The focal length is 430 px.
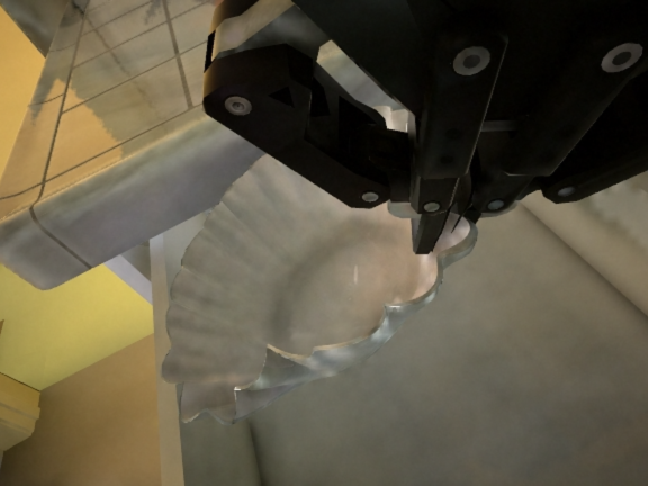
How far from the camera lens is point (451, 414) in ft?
0.926

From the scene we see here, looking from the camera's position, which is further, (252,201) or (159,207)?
(159,207)

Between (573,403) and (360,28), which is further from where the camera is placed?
(573,403)

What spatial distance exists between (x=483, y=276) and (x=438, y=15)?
0.298 metres

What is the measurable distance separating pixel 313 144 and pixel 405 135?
38 mm

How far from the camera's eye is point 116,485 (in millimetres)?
1158

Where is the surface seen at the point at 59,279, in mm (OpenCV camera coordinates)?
(-180, 25, 300)

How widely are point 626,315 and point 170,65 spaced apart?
0.397 metres

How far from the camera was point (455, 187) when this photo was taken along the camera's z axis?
0.376 ft

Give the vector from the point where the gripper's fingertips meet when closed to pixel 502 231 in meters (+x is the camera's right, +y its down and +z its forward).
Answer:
(0.109, -0.005, 0.190)

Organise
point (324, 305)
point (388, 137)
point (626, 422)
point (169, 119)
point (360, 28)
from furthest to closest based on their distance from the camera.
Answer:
point (169, 119)
point (626, 422)
point (324, 305)
point (388, 137)
point (360, 28)

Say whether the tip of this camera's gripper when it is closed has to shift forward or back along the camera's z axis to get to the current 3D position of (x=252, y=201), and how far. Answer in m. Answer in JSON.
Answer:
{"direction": "forward", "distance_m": 0.067}

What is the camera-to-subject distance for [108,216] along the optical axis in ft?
0.924

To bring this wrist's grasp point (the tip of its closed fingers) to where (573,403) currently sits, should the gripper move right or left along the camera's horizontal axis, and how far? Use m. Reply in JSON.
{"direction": "right", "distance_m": 0.112}

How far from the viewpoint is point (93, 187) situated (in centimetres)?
27.0

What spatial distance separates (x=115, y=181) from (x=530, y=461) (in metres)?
0.303

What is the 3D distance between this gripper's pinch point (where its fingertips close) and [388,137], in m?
0.059

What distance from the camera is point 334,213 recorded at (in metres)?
0.238

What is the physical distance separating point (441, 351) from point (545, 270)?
0.103m

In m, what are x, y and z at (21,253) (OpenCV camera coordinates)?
(-0.190, 0.007, 0.279)

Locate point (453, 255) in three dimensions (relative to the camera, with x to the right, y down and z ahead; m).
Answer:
(0.041, 0.004, 0.132)

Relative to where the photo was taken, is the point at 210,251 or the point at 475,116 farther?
the point at 210,251

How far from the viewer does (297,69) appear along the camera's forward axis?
3.24 inches

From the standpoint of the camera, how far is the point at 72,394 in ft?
4.646

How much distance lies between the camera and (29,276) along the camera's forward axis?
29.2 centimetres

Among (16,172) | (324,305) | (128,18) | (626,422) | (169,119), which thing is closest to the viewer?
(324,305)

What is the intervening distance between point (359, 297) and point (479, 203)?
0.096 metres
